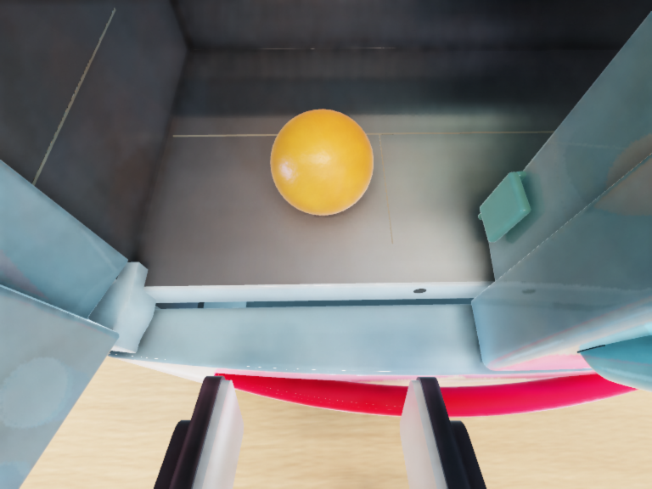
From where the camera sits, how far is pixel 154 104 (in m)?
0.192

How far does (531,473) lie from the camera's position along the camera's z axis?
31.0 centimetres

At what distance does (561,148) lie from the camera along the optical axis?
114mm

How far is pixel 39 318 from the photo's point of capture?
0.344ft

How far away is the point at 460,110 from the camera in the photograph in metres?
0.218

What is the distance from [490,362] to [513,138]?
0.135m

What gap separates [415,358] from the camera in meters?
0.164

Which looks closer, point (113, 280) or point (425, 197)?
point (113, 280)

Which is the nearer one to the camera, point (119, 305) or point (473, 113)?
point (119, 305)

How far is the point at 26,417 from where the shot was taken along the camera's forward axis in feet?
0.371

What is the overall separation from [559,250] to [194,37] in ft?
0.844

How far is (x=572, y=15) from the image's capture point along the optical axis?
229 millimetres

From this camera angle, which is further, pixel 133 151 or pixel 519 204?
pixel 133 151

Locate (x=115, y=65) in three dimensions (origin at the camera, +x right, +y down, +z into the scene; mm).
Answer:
(-97, -82, 156)

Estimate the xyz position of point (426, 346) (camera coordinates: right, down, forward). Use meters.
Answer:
(0.049, 0.050, 0.166)

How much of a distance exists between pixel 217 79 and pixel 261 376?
194mm

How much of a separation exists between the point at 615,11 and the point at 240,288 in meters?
0.301

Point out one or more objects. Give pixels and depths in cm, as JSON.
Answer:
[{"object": "rounded orange toy", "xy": [328, 145], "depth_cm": 14.1}]
